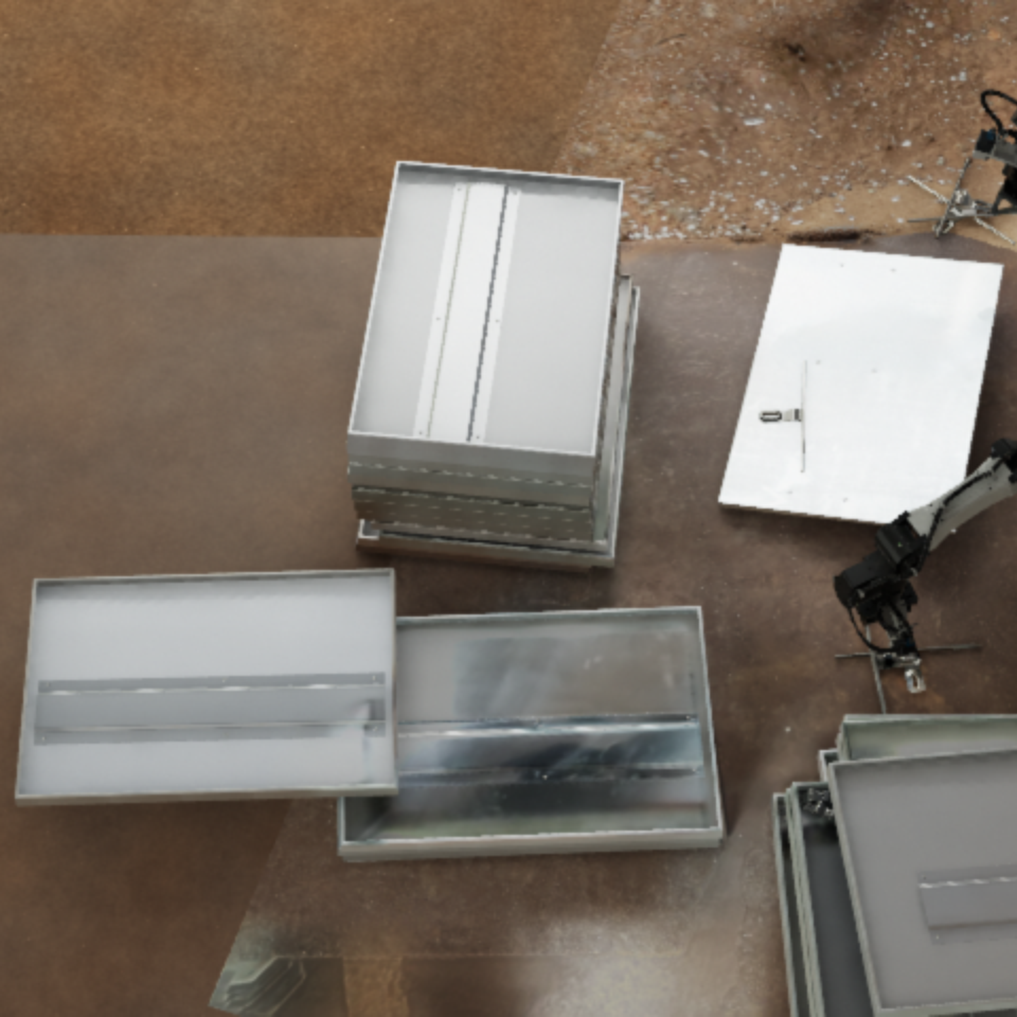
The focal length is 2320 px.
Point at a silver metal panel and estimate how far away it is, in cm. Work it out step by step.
Location: (920, 414)
Edges: (752, 366), (978, 407)
Span in the image = √((978 − 752)² + (407 − 366)²) = 230 px
Actual span ≈ 42.6 cm
Depth = focal length × actual span / span in the image = 2320 × 42.6 / 230 = 429.7 cm
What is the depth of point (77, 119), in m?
4.79
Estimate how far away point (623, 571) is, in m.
4.16
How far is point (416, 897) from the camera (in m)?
3.82
